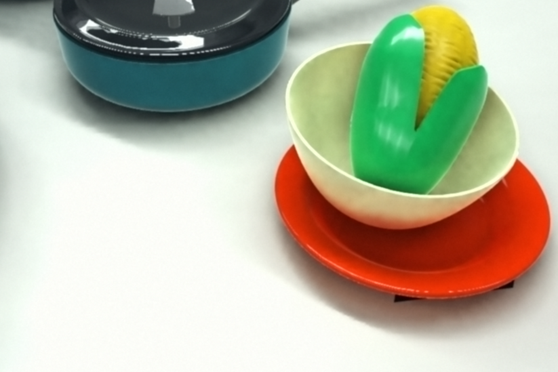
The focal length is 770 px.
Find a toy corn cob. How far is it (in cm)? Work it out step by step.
Pixel: (394, 113)
Opposite edges: (358, 83), (479, 113)
Apparent size = √((479 - 358)² + (113 - 83)²) = 125 px
Actual size ≈ 4.2 cm
Distance from the camera = focal length × actual size / apparent size = 770 × 4.2 / 125 = 25.9 cm
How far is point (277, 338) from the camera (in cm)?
24.5
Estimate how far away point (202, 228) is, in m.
0.286
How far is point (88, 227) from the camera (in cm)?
28.8
